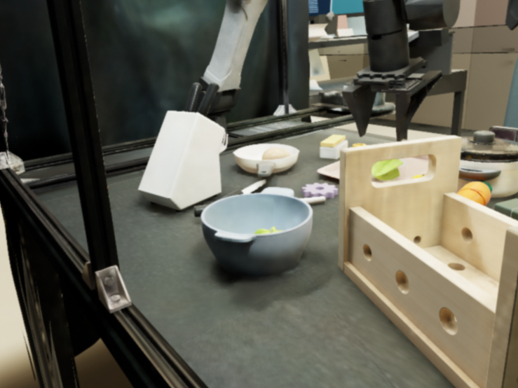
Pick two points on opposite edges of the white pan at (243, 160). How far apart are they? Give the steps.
True size ≈ 11.1 cm
Edge pixels: (235, 160), (297, 160)
Size in pixels = 297 − 235 = 62 px
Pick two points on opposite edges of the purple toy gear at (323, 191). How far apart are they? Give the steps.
True size ≈ 5.3 cm
Edge pixels: (302, 191), (337, 191)
Size in pixels = 337 − 302 = 35 px
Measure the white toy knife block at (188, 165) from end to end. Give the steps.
True size ≈ 14.1 cm
Edge pixels: (173, 208), (206, 117)
Size in pixels = √((206 − 173)² + (208 − 117)²) = 97 px
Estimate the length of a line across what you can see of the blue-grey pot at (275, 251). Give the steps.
True size ≈ 11.0 cm
Edge pixels: (208, 246), (312, 221)
Size in pixels = √((312 − 208)² + (246 − 221)²) = 107 px
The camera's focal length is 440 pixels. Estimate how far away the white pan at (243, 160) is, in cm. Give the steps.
Depth = focal length × true size / size in pixels = 440 × 11.1 / 62 = 78.8 cm
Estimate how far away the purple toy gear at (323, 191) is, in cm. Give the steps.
Depth = focal length × true size / size in pixels = 440 × 5.3 / 35 = 66.6 cm
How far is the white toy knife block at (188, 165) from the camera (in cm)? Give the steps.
Depth = focal length × true size / size in pixels = 440 × 14.1 / 97 = 64.0 cm
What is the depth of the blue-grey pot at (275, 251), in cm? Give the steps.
Depth = focal length × true size / size in pixels = 440 × 11.0 / 107 = 45.2 cm
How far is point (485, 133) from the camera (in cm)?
62.2
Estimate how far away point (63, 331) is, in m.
0.955
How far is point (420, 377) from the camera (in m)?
0.305
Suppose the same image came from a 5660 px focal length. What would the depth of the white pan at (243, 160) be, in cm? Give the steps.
Depth = focal length × true size / size in pixels = 5660 × 11.1 / 62 = 1013.3 cm
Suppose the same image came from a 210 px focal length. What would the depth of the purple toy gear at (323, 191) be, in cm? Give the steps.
Depth = focal length × true size / size in pixels = 210 × 5.3 / 35 = 31.8 cm
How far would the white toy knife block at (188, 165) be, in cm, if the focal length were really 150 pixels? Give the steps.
Depth = focal length × true size / size in pixels = 150 × 14.1 / 97 = 21.8 cm
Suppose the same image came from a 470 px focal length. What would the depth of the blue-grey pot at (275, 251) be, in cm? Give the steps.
Depth = focal length × true size / size in pixels = 470 × 11.0 / 107 = 48.3 cm
